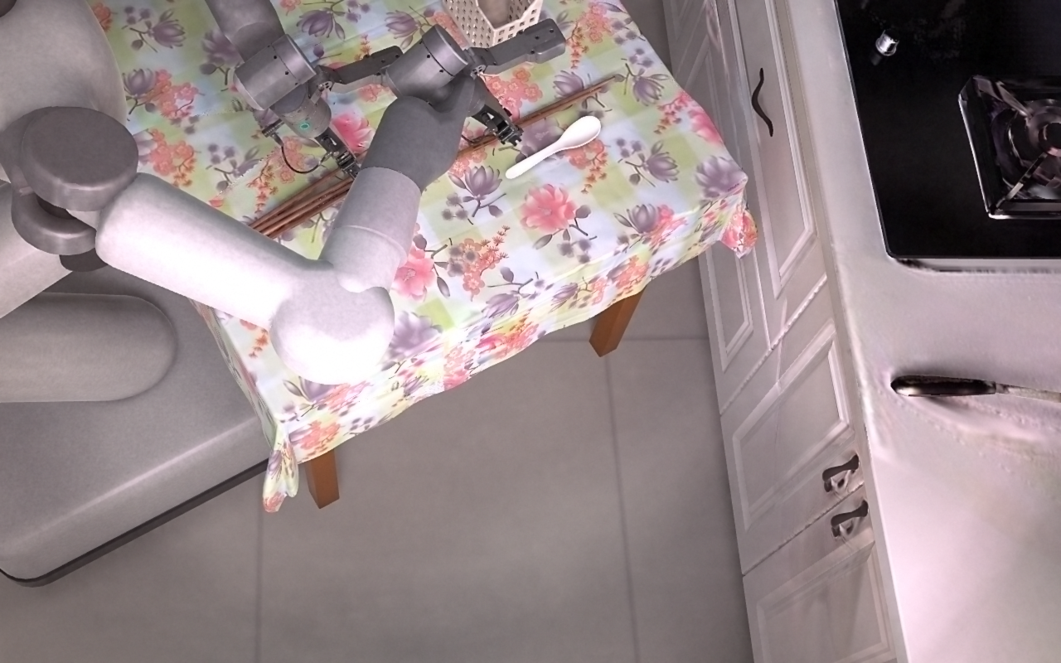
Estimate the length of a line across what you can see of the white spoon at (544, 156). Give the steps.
Real size ≈ 16.0 cm
Endpoints: (512, 178), (599, 120)
Apparent size = sqrt((599 - 512)^2 + (178 - 120)^2) = 105 px
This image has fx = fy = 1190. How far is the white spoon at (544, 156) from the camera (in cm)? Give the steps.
Depth = focal length * real size / apparent size = 1190 * 16.0 / 105 = 181.3 cm
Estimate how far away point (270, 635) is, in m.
2.15
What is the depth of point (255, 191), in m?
1.69
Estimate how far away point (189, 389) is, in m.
2.03
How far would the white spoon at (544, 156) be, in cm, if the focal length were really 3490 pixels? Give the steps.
Depth = focal length * real size / apparent size = 3490 * 16.0 / 105 = 531.8 cm
